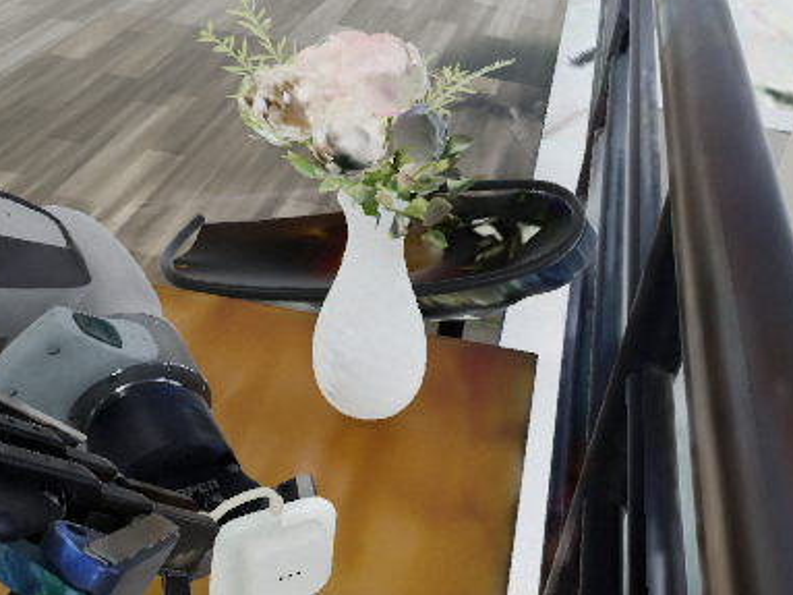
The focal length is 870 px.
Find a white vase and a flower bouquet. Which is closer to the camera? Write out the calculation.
White vase: at (373, 355), depth ≈ 74.3 cm
Flower bouquet: at (338, 90), depth ≈ 62.9 cm
Depths: 62.9 < 74.3
Closer to the camera: flower bouquet
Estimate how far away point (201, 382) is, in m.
0.52
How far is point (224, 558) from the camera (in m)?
0.36
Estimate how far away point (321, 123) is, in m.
0.61
